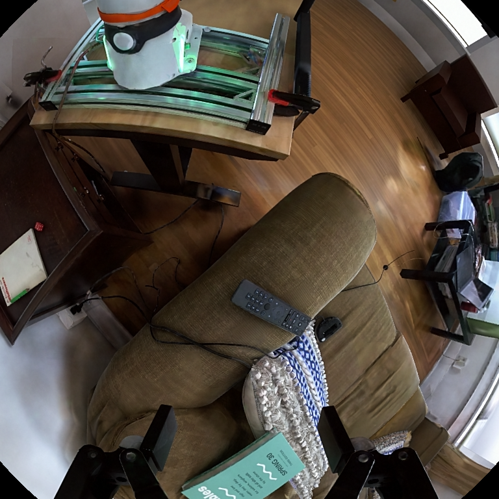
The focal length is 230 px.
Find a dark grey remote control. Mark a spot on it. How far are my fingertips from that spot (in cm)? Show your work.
Where the fingertips would meet: at (247, 407), depth ~ 11.6 cm
Dark grey remote control: at (246, 297), depth ~ 36.8 cm
Ahead = object depth - fingertip depth = 36.8 - 11.6 = 25.2 cm
Right of the fingertips ~ -0.4 cm
Down from the fingertips ~ -1.8 cm
Distance = sqrt(ahead**2 + right**2 + down**2) = sqrt(25.2**2 + (-0.4)**2 + (-1.8)**2) = 25.3 cm
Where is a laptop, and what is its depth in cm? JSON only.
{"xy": [475, 292], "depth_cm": 83.8}
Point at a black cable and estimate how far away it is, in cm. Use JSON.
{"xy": [188, 339], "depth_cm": 37.3}
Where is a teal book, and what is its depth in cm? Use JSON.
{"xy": [271, 459], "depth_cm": 31.2}
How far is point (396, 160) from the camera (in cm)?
137.8
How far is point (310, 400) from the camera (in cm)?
51.0
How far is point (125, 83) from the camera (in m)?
0.28
